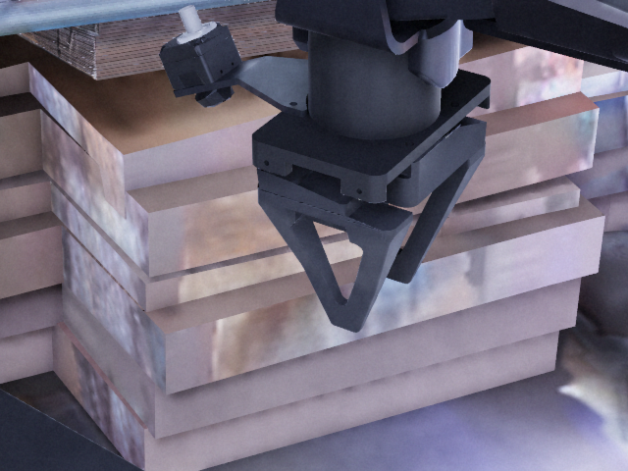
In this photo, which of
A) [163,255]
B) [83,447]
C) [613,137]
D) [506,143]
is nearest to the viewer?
[83,447]

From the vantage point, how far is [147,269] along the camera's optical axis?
1.099 meters

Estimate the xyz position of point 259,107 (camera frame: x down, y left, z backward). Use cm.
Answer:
(-7.3, 3.1, -112.6)

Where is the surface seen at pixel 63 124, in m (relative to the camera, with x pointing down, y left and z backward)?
(-0.066, 0.148, -1.160)

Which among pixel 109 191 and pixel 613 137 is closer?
pixel 109 191

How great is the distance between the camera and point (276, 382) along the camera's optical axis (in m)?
1.171

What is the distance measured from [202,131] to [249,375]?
5.98 inches

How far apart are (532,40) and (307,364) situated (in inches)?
18.37

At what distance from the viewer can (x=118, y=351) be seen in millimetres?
1170

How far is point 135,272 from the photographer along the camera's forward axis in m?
1.109

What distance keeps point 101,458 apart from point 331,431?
44.2cm

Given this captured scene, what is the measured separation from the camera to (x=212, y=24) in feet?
2.883

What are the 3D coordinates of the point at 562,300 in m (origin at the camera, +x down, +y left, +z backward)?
(0.041, -0.158, -1.250)

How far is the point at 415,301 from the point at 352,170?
0.376m

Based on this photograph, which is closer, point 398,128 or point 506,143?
point 398,128

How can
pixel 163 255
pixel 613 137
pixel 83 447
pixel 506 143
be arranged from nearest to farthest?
pixel 83 447 < pixel 163 255 < pixel 506 143 < pixel 613 137

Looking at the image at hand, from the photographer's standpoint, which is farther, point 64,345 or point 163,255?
point 64,345

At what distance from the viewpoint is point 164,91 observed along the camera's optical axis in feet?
3.764

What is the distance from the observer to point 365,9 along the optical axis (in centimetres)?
77.9

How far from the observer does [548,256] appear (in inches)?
47.53

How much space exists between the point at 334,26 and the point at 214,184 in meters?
0.328

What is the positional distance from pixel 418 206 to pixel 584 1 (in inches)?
26.46

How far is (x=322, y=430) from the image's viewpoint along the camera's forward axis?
1.221 metres
